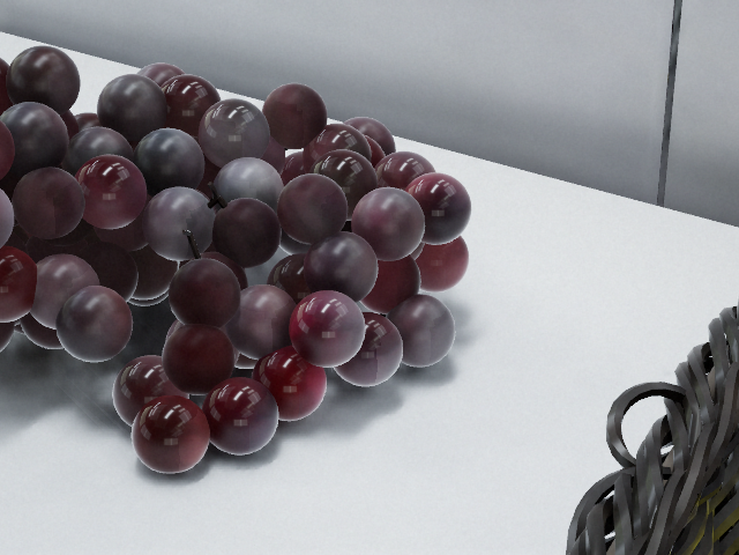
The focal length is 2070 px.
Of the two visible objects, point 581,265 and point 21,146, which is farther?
point 581,265

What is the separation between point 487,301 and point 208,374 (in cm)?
10.6

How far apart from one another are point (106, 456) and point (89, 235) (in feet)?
0.24

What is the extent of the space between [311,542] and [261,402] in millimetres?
41

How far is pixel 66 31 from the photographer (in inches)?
29.94

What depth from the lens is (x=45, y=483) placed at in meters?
0.50

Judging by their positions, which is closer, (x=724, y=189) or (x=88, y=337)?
(x=88, y=337)

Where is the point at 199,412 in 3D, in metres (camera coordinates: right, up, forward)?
(-0.041, -0.033, 0.503)

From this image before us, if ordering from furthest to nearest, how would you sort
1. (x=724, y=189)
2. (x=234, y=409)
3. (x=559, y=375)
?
(x=724, y=189)
(x=559, y=375)
(x=234, y=409)

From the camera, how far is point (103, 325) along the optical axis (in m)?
0.51

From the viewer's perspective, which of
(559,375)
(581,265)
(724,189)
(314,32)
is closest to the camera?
(559,375)

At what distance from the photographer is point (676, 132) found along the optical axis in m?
0.65

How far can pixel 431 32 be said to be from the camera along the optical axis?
0.68 metres

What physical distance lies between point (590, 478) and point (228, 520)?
0.09m

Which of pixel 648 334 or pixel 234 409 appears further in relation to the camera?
pixel 648 334

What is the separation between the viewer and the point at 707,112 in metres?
0.64

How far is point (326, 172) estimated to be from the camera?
1.788ft

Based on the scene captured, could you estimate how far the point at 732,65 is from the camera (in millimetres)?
631

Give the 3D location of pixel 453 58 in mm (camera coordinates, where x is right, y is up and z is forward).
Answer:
(28, 72, 682)

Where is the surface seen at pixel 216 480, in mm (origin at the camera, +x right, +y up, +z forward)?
(-37, -49, 503)

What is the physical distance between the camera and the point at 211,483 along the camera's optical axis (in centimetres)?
50.2

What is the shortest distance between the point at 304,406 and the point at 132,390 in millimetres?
43

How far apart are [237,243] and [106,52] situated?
0.25 meters
